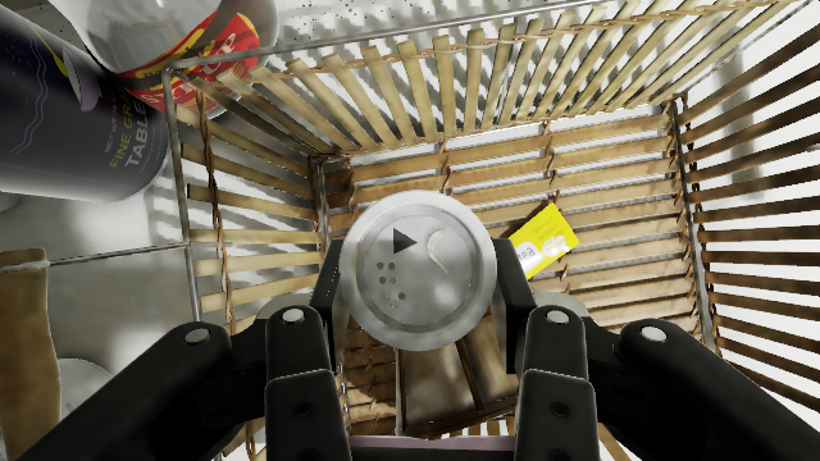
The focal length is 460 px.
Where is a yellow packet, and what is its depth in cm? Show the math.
Position in the image: (533, 255)
Edges: (527, 223), (554, 261)
Span in the image = √((554 - 527)² + (261 - 223)²) = 47 px
Physical span ≈ 3.0 cm
Distance = focal length × physical span / span in the image = 460 × 3.0 / 47 = 29.4 cm
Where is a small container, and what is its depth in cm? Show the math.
Position in the image: (434, 288)
Edges: (417, 189), (417, 350)
Span in the image = 350 - 189 = 161 px
Physical span ≈ 4.2 cm
Distance = focal length × physical span / span in the image = 460 × 4.2 / 161 = 12.0 cm
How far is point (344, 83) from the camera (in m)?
0.235
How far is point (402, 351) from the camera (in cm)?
24.9
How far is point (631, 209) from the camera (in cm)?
30.2
